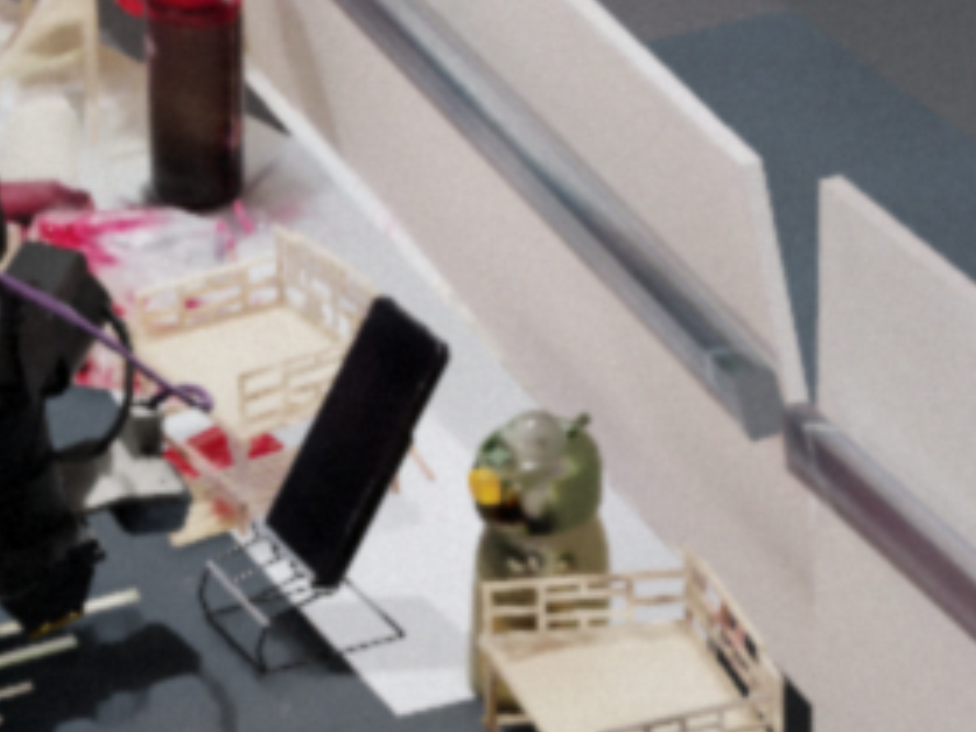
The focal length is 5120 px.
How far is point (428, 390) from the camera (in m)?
2.927
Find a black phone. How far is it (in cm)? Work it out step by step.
Location: (362, 404)
Opposite edges: (297, 558), (417, 318)
Span in the image = √((417 - 297)² + (558 - 318)²) = 268 px
Real span ≈ 15.8 cm
Depth = focal length · real span / span in the image = 5120 · 15.8 / 268 = 301.9 cm
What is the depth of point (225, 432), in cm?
309.3
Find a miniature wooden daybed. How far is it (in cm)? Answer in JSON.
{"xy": [662, 730], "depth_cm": 280.3}
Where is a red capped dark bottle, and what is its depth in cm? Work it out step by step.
Location: (201, 68)
Opposite edges: (147, 108), (244, 108)
Span in the image = 244 - 147 = 97 px
Real span ≈ 6.5 cm
Depth = focal length · real span / span in the image = 5120 · 6.5 / 97 = 343.1 cm
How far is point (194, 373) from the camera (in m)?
3.139
